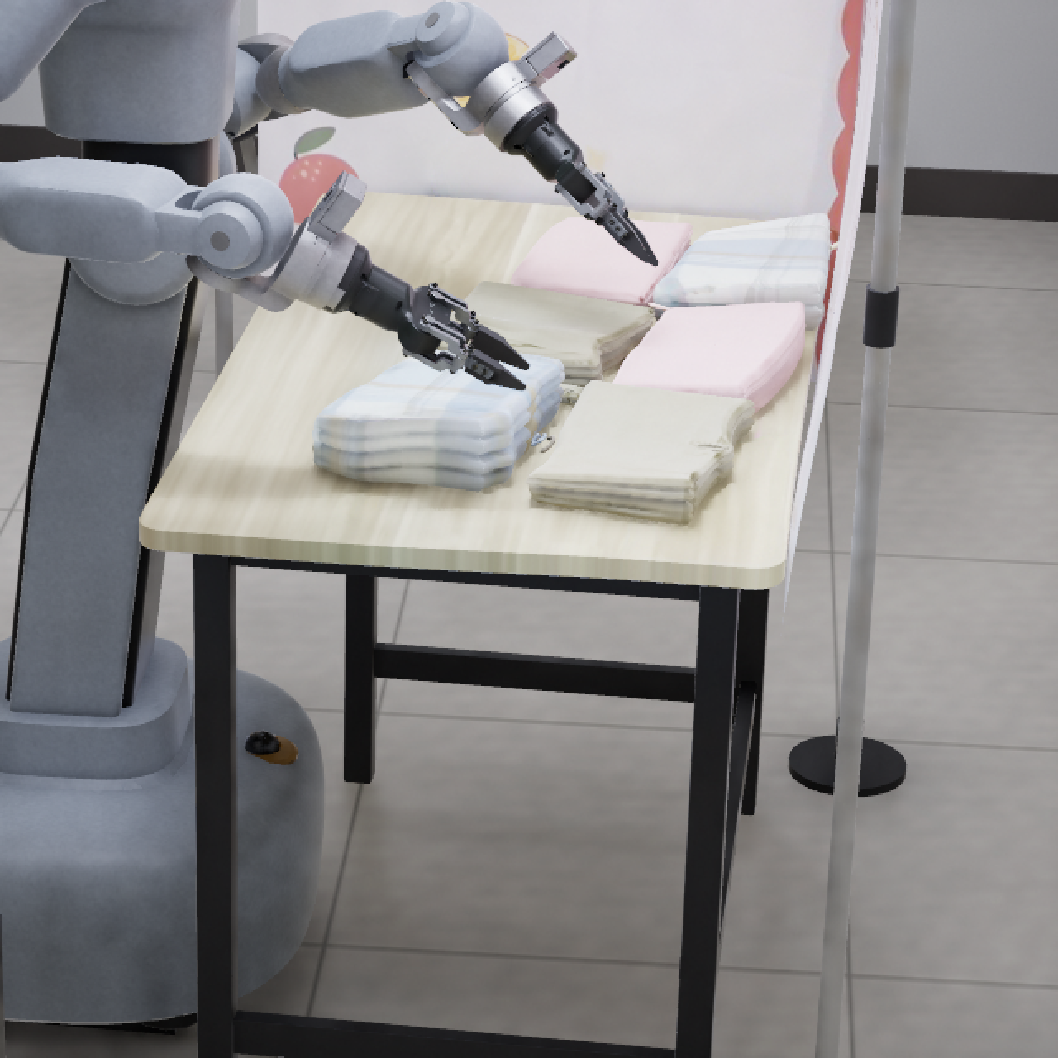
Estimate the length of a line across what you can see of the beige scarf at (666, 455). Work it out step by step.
Actual size ~ 17.2 cm
Endpoints: (557, 441), (733, 464)
Size in pixels = sqrt((733 - 557)**2 + (464 - 441)**2) = 177 px
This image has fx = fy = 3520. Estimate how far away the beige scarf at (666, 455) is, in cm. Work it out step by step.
Depth = focal length * actual size / size in pixels = 3520 * 17.2 / 177 = 342.1 cm
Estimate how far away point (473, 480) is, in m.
3.342
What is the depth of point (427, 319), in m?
3.239
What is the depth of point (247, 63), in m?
3.875
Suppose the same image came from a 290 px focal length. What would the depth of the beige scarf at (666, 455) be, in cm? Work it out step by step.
Depth = focal length * actual size / size in pixels = 290 * 17.2 / 177 = 28.2 cm
